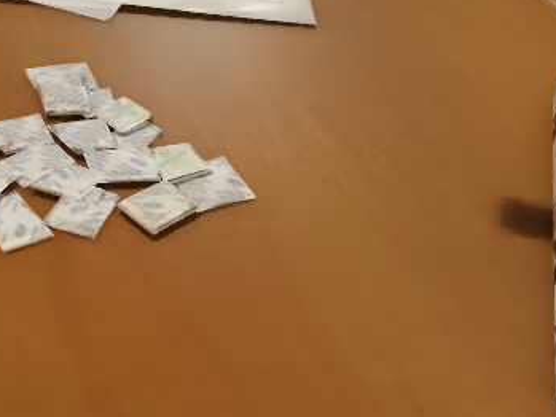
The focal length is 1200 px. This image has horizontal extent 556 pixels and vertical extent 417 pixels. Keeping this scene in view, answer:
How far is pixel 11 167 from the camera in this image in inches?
25.32

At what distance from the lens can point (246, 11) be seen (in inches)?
32.15

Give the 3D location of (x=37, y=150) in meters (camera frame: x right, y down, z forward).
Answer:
(-0.134, -0.032, 0.662)

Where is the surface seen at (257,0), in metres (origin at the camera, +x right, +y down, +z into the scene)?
(-0.014, -0.144, 0.831)

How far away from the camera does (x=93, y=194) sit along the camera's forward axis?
0.64 m

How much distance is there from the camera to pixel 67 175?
644 mm

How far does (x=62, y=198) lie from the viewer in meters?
0.64

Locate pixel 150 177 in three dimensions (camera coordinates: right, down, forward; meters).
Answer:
(-0.070, -0.017, 0.657)

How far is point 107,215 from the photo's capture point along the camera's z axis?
630 mm

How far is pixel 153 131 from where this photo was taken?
695 mm

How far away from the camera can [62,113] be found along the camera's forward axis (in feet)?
2.26

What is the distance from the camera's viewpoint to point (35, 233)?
609 mm
